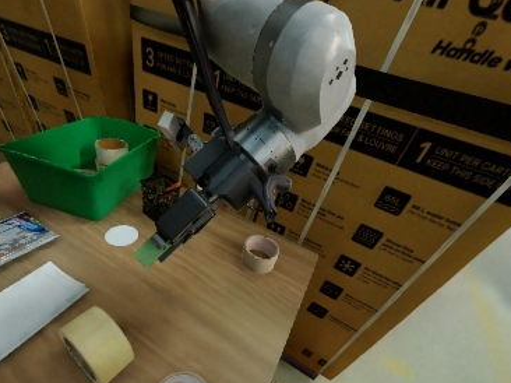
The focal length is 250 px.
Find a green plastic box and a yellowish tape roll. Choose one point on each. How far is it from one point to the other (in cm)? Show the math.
Green plastic box: pixel (66, 153), depth ≈ 70.4 cm
Yellowish tape roll: pixel (105, 340), depth ≈ 32.8 cm
Offset across the image ≈ 47.1 cm
Depth offset = 70.4 − 32.8 = 37.6 cm
Distance = √(offset across the image² + depth offset²) = √(47.1² + 37.6²) = 60.3 cm
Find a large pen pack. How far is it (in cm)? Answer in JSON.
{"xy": [10, 243], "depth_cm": 49.8}
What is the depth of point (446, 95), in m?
0.450
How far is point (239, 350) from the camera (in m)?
0.447
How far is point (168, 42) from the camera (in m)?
0.672
